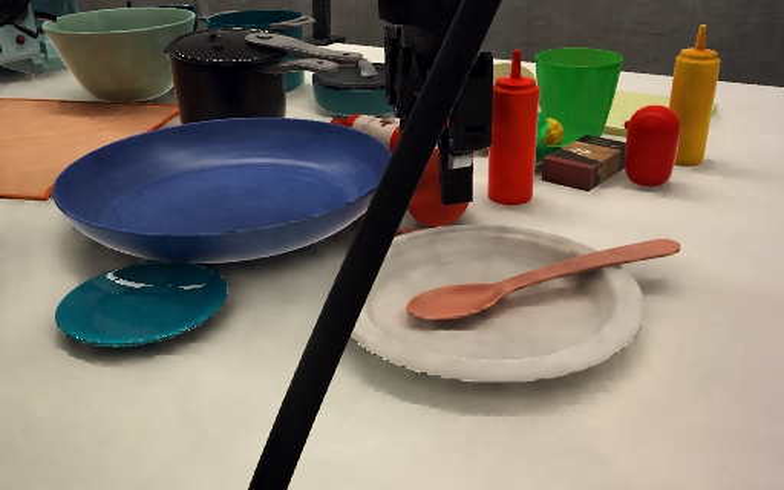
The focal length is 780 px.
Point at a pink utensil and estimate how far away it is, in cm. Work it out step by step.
Pixel: (457, 305)
Edges: (408, 312), (679, 250)
Span in the image = √((679 - 408)² + (312 - 250)²) = 278 px
Physical span ≈ 16.8 cm
Distance from the camera = focal length · physical span / span in the image = 780 · 16.8 / 278 = 47.1 cm
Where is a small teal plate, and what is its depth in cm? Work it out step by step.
Pixel: (179, 303)
Edges: (55, 321), (226, 286)
Span in the image = √((226 - 55)² + (321 - 286)²) = 175 px
Physical span ≈ 9.7 cm
Distance from the camera = focal length · physical span / span in the image = 780 · 9.7 / 175 = 43.2 cm
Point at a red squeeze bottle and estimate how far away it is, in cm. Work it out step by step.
Pixel: (509, 140)
Edges: (509, 204), (518, 50)
Span in the image = √((518 - 509)² + (204 - 50)²) = 154 px
Physical span ≈ 11.5 cm
Distance from the camera = focal length · physical span / span in the image = 780 · 11.5 / 154 = 58.2 cm
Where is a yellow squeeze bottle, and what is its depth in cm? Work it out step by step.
Pixel: (703, 78)
Edges: (680, 166), (704, 24)
Span in the image = √((704 - 680)² + (166 - 24)²) = 144 px
Physical span ≈ 11.7 cm
Distance from the camera = focal length · physical span / span in the image = 780 · 11.7 / 144 = 63.4 cm
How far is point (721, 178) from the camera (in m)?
0.639
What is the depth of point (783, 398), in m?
0.377
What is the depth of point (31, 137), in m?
0.780
